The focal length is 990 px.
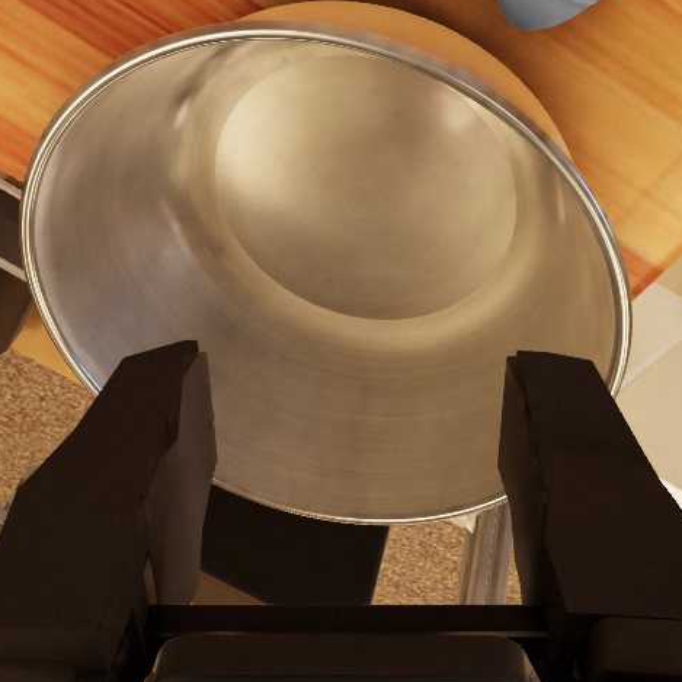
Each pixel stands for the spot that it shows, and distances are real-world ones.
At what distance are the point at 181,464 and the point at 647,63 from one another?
12.2 cm

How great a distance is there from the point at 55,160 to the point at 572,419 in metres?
0.109

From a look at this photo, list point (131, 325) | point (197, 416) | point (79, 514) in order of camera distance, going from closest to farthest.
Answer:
1. point (79, 514)
2. point (197, 416)
3. point (131, 325)

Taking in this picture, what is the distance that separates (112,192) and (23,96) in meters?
0.036

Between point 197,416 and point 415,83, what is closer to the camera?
point 197,416

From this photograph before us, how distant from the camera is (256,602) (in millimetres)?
497

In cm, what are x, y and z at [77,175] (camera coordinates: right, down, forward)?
(-5.1, -3.2, 19.4)

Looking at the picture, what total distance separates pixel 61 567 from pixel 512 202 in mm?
139

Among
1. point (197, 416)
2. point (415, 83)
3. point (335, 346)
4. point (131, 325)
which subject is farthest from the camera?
point (335, 346)

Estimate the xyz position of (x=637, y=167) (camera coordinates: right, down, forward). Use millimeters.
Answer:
(61, -36, 200)

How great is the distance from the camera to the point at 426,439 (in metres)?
0.229

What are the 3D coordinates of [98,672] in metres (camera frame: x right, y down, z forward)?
(-0.023, 0.032, 0.098)

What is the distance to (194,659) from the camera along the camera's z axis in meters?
0.070

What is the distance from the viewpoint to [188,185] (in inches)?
8.94

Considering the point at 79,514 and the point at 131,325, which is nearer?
the point at 79,514

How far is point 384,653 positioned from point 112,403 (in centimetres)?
6.5

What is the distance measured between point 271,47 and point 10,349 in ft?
3.125

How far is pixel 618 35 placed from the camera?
184 mm

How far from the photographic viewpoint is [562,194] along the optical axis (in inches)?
7.92

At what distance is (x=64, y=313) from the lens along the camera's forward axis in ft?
0.681

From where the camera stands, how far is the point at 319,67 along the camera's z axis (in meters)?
0.202

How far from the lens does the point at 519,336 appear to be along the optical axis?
0.735 feet

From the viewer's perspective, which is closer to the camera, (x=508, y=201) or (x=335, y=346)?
(x=508, y=201)
